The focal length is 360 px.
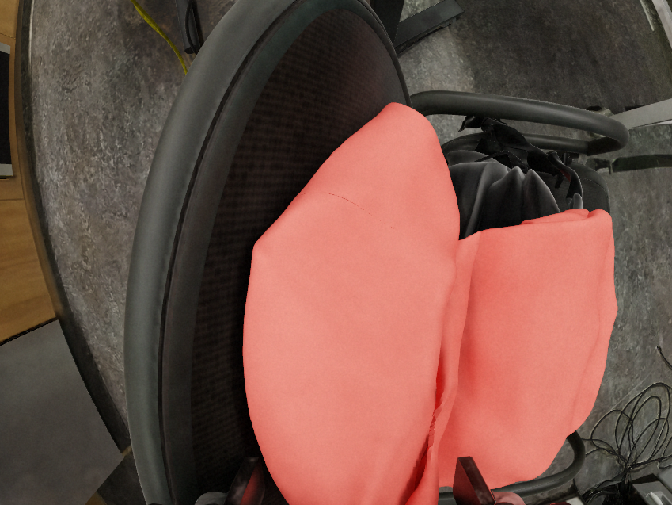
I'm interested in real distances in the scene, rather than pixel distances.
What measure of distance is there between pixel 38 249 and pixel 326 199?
4.958ft

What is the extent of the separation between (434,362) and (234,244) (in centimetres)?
8.3

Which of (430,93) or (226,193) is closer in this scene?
(226,193)

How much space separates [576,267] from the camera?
17.2 cm

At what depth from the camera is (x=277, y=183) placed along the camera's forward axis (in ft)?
0.439

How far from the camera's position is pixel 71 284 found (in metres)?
1.143

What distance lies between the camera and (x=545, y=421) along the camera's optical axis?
165 mm

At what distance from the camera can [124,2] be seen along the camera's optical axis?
3.267 feet

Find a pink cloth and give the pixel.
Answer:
(381, 365)

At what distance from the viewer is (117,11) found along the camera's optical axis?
1002mm

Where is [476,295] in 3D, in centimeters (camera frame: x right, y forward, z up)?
(7.8, 19.0, -2.4)

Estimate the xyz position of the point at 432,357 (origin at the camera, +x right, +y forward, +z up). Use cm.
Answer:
(3.4, 12.2, -3.7)

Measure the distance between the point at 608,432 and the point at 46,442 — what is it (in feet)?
6.980

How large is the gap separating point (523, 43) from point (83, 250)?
1699 mm

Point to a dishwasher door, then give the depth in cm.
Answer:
[12, 483], 58.4 cm

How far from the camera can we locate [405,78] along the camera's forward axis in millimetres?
986

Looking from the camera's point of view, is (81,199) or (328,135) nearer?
(328,135)

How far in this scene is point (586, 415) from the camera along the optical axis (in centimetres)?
22.3

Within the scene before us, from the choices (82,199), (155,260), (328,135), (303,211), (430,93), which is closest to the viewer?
(155,260)
